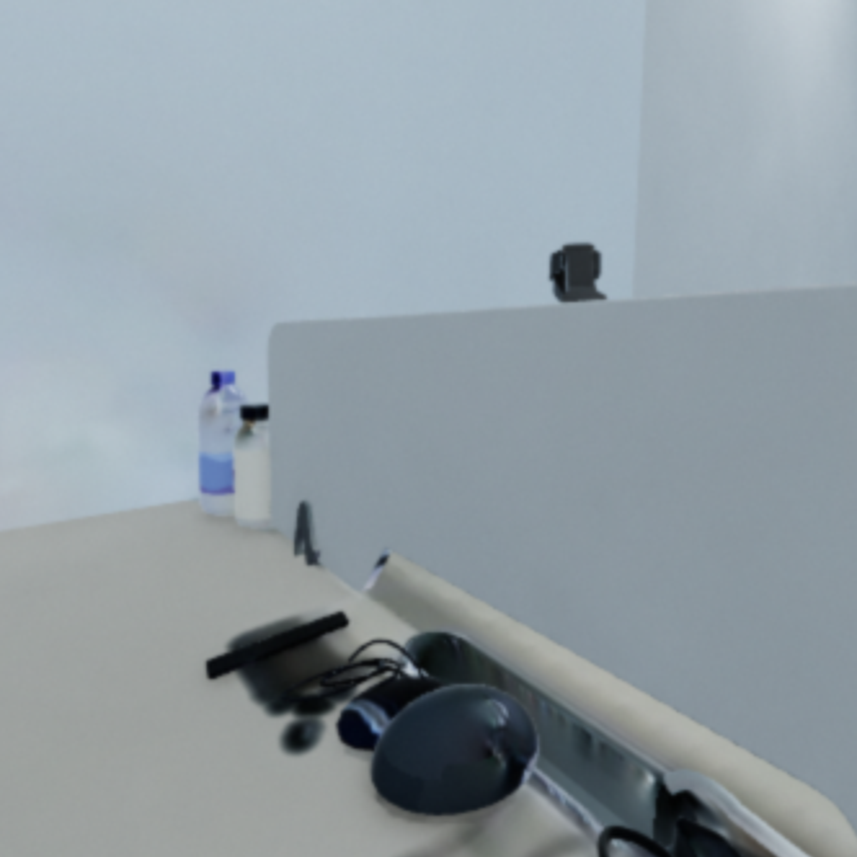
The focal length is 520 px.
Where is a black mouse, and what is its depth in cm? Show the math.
Location: (427, 736)
Endpoints: (374, 749), (539, 749)
Span in pixels = 539 − 374 = 165 px
True span ≈ 9.0 cm
Distance from the camera = focal length × true span ÷ span in pixels = 520 × 9.0 ÷ 165 = 28.4 cm
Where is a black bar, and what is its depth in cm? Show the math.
Location: (256, 654)
Endpoints: (206, 670), (348, 618)
Span in pixels = √((348 − 206)² + (670 − 618)²) = 151 px
True span ≈ 11.3 cm
Distance from the camera = focal length × true span ÷ span in pixels = 520 × 11.3 ÷ 151 = 38.9 cm
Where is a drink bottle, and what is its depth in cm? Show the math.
Location: (259, 458)
Endpoints: (250, 420), (254, 529)
Span in pixels = √((254 − 250)² + (529 − 420)²) = 109 px
True span ≈ 13.5 cm
Distance from the camera = focal length × true span ÷ span in pixels = 520 × 13.5 ÷ 109 = 64.4 cm
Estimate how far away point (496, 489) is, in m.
0.330
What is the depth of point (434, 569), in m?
0.386
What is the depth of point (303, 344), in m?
0.544
